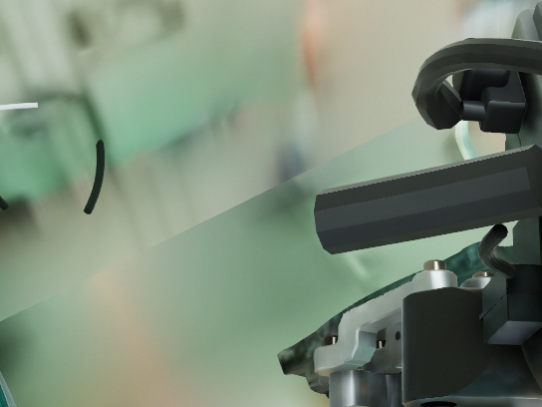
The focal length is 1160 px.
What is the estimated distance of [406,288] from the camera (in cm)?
26.5

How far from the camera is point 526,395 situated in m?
0.24

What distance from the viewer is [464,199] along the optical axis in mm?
177

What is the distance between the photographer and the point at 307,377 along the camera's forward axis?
36.3cm

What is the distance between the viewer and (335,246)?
18.9cm

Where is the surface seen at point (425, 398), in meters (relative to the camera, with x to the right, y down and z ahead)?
(0.033, 0.041, 0.244)

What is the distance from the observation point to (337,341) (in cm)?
28.8

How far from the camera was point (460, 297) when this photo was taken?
0.25m

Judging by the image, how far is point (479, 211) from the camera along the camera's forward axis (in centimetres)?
17.7

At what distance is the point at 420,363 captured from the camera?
0.25 metres
